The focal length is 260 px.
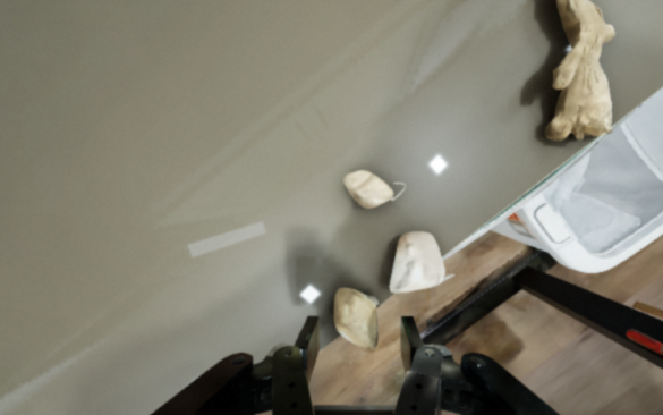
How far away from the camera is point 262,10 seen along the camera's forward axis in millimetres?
172

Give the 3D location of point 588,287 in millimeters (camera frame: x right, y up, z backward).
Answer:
(1112, -340, -968)

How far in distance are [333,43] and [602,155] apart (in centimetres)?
89.4

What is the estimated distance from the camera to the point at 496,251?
3.321 ft

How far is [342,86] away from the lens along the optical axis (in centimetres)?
16.8

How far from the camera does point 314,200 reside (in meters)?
0.174

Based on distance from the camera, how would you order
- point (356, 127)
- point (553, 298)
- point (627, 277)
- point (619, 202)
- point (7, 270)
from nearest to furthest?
point (356, 127) < point (7, 270) < point (619, 202) < point (553, 298) < point (627, 277)

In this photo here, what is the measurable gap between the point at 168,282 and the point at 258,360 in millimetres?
79

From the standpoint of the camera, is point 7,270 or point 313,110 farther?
point 7,270

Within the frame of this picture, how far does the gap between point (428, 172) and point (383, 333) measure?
1101 millimetres

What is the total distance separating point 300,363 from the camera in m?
0.111

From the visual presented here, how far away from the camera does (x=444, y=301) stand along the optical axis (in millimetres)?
1051

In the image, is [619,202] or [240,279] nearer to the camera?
[240,279]

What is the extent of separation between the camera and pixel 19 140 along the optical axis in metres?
0.197

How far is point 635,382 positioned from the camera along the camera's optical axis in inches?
37.74

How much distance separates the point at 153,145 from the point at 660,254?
1.703m

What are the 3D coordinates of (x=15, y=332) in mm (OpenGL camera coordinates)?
(-205, -84, -205)

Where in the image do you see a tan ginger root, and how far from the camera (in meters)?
[586,95], 0.130 meters
